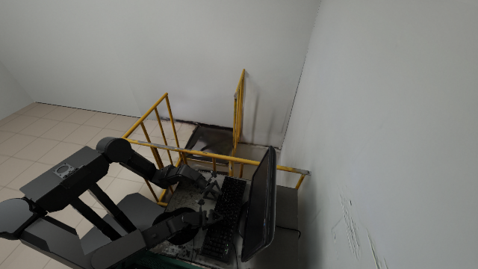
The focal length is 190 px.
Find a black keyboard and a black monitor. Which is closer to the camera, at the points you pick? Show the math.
Black keyboard: at (226, 207), depth ~ 104.9 cm
Black monitor: at (256, 240), depth ~ 71.8 cm
Comparison: 71.8 < 104.9
Closer: black monitor
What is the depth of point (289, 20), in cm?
168.2
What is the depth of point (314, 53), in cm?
150.2
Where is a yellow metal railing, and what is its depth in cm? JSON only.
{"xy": [183, 150], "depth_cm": 121.8}
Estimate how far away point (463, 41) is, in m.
0.33
